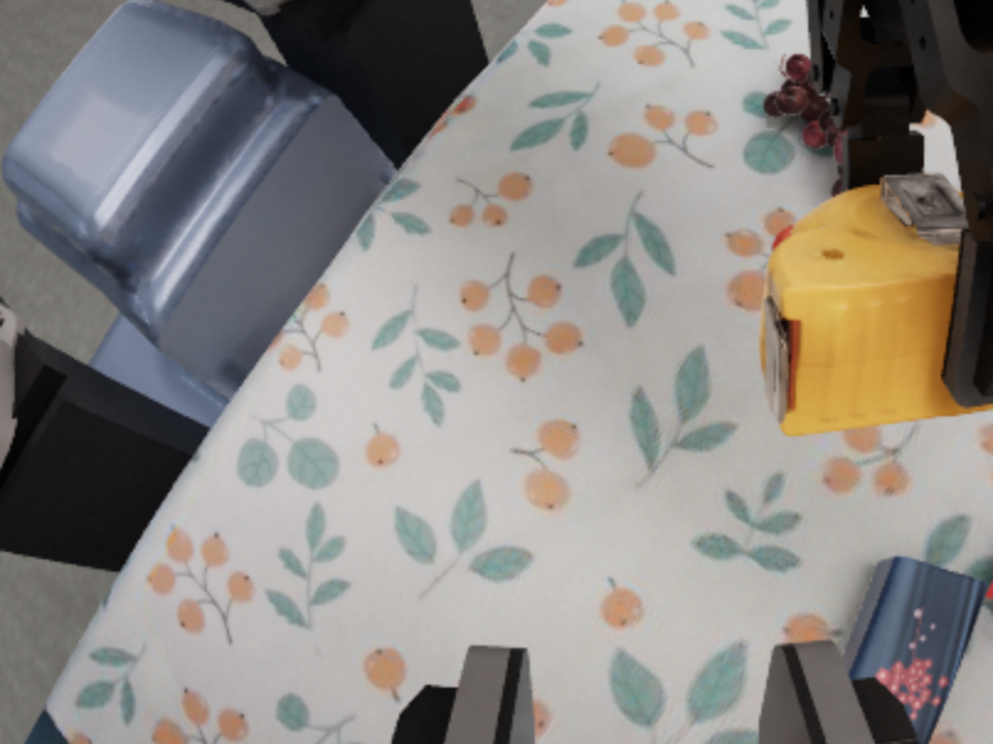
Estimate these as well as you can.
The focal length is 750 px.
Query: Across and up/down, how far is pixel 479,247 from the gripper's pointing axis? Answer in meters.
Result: 0.085 m left, 0.036 m down.
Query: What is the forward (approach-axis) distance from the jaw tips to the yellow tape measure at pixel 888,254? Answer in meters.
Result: 0.079 m.
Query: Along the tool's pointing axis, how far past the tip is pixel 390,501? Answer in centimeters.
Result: 29.0 cm.
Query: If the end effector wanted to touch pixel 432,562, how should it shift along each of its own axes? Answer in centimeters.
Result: 10.1 cm left, 18.3 cm down, 26.7 cm forward.
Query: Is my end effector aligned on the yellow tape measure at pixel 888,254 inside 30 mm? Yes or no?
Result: No.
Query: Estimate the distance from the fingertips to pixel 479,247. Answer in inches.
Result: 15.9 in.
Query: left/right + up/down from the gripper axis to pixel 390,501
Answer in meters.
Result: 0.128 m left, 0.158 m down.
